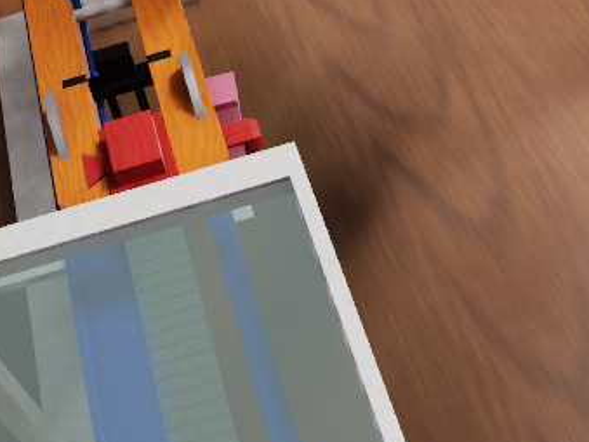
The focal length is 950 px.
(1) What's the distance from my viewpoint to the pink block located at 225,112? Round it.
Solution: 0.48 m
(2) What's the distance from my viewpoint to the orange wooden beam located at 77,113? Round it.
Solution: 0.48 m
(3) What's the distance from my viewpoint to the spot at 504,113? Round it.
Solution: 0.67 m
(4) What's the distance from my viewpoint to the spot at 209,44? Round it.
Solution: 0.73 m
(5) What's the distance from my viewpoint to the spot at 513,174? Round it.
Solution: 0.64 m
